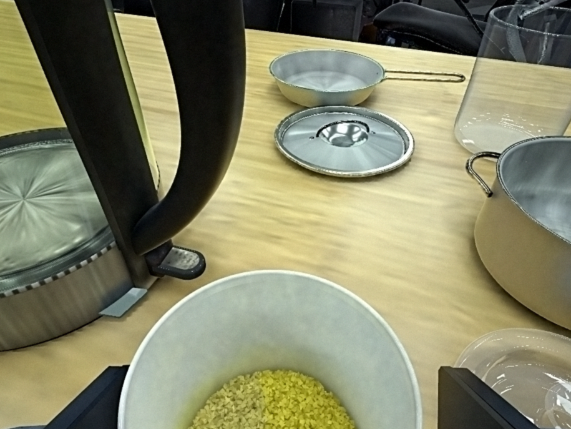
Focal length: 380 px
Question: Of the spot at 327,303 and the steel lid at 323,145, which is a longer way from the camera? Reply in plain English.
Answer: The steel lid at 323,145, by depth.

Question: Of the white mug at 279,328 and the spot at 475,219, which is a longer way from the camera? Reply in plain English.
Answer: The spot at 475,219, by depth.

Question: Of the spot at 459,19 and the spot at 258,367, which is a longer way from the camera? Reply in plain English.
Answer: The spot at 459,19, by depth.

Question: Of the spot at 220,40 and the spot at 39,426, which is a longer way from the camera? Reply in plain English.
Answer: The spot at 220,40, by depth.

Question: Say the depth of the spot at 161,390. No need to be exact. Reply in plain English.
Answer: 11 cm.

